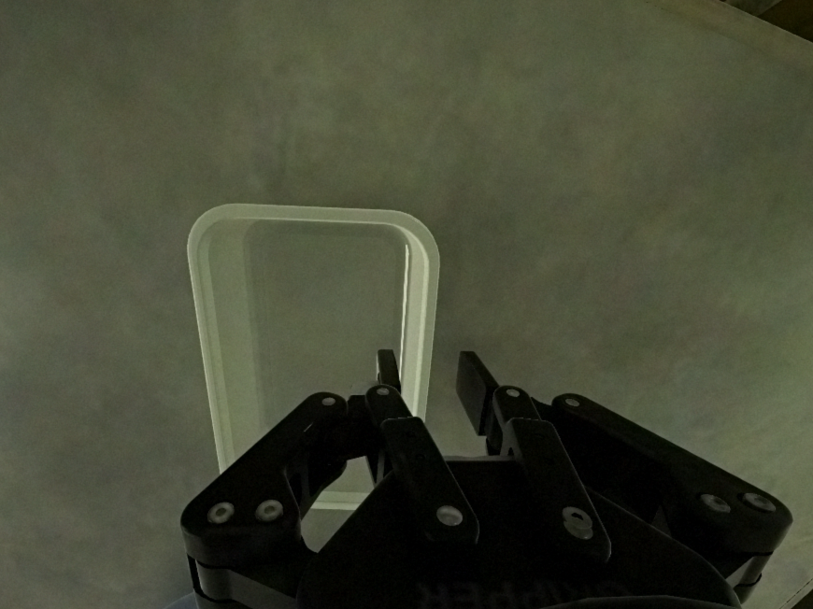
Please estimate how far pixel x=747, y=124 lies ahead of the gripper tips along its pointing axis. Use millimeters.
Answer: About 34 millimeters, forward only.
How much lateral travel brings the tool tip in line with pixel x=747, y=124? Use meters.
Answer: Best guess: 0.15 meters right.
